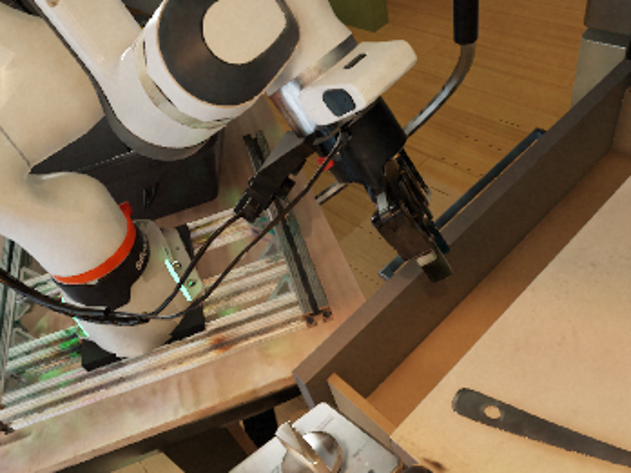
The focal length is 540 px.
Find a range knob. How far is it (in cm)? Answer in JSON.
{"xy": [316, 461], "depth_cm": 40.7}
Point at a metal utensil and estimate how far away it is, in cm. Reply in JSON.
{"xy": [472, 410], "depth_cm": 45.5}
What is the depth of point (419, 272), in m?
0.626
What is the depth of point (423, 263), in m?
0.493
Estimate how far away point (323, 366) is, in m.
0.578
